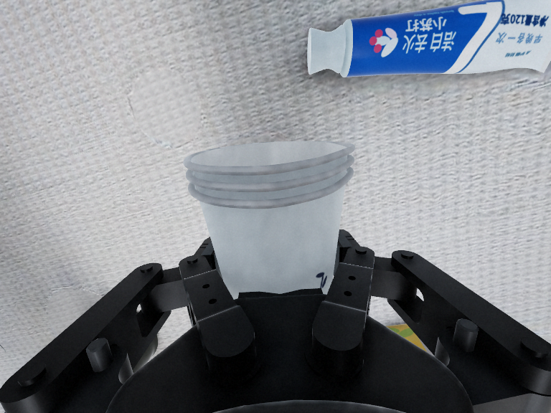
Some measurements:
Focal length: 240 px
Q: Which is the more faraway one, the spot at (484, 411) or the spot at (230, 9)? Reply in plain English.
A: Of the spot at (484, 411) and the spot at (230, 9), the more distant from the viewpoint is the spot at (230, 9).
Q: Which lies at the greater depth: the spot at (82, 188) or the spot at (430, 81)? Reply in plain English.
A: From the camera's viewpoint, the farther of the spot at (82, 188) and the spot at (430, 81) is the spot at (82, 188).
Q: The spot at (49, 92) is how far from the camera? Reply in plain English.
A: Along the camera's viewing axis, the spot at (49, 92) is 22.4 centimetres out.
